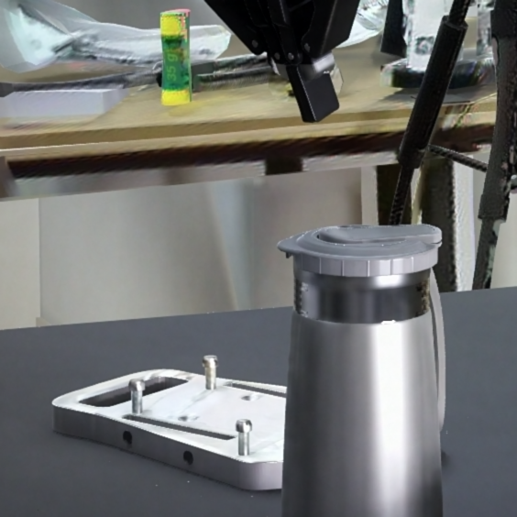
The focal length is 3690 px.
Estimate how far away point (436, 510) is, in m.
2.136
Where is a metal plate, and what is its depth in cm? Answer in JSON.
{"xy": [202, 441], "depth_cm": 249.1}
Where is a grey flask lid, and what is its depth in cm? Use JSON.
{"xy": [325, 247], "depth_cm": 208.7}
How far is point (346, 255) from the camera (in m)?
2.079
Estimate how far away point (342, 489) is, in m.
2.104
